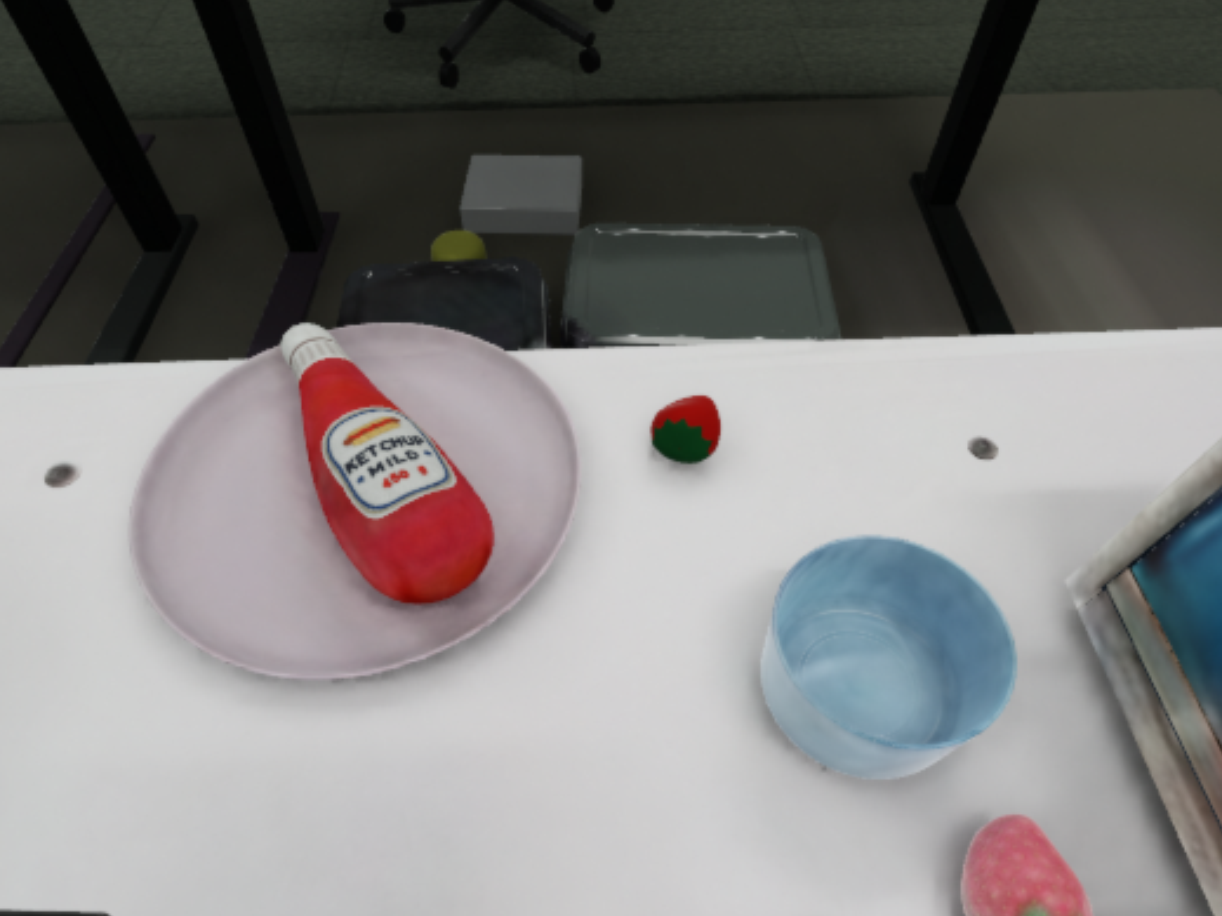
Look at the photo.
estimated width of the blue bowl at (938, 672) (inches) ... 4.7
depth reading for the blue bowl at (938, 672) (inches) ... 16.1
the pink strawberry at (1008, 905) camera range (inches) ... 12.3
